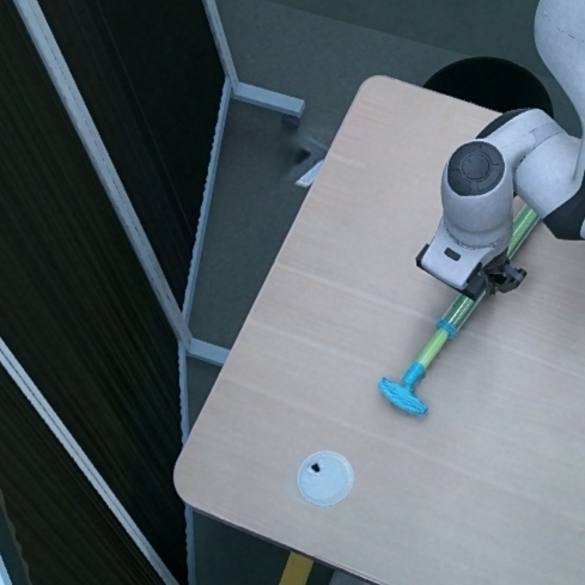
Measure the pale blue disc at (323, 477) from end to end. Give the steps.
True span: about 6.9 cm
Edge pixels: (299, 477), (351, 477)
Apparent span = 351 - 299 = 52 px
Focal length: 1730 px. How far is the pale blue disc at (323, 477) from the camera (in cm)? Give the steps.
Depth = focal length * true span / apparent span = 1730 * 6.9 / 52 = 229.6 cm
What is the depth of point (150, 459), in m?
2.537
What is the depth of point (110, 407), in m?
2.286
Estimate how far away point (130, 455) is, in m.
2.394
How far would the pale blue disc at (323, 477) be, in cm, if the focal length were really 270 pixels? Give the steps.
Depth = focal length * true span / apparent span = 270 * 6.9 / 52 = 35.8 cm
